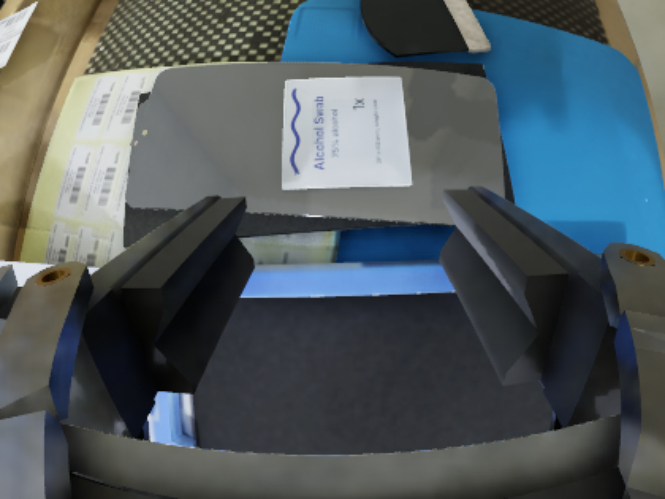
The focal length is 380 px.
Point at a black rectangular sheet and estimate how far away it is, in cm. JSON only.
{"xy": [258, 227], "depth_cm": 14.7}
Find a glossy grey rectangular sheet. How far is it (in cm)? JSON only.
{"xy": [190, 127], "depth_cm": 15.2}
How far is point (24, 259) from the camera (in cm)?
15.5
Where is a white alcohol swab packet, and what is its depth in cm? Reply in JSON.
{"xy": [322, 124], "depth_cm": 14.9}
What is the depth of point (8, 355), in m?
0.026
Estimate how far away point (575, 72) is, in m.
0.164
